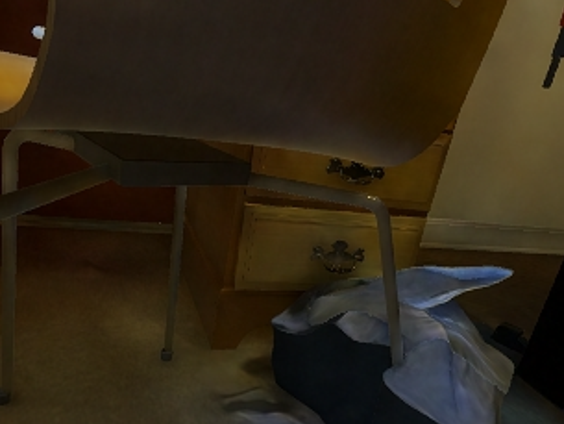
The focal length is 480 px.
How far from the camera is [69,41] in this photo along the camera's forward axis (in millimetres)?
228

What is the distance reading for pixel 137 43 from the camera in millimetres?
250

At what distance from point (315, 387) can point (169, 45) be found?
59.2 cm

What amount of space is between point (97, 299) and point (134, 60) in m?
0.783

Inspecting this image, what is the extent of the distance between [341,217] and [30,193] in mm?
586

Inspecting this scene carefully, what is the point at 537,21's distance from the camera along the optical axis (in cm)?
156.4

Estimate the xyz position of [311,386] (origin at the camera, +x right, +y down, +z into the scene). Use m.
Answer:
(0.044, 0.272, 0.722)

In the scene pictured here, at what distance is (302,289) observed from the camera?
85.2 cm

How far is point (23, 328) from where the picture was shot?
0.791m

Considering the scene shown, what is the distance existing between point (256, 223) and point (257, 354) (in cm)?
25.4

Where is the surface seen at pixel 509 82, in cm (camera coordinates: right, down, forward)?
(71.5, -39.9, 160.2)

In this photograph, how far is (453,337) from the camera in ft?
2.018

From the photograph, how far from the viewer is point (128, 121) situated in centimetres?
29.4

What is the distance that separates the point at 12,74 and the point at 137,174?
0.128 meters

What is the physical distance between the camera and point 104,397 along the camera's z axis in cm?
66.9

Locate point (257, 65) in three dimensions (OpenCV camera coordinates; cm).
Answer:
(-1.6, -8.7, 30.1)

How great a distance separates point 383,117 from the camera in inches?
15.91
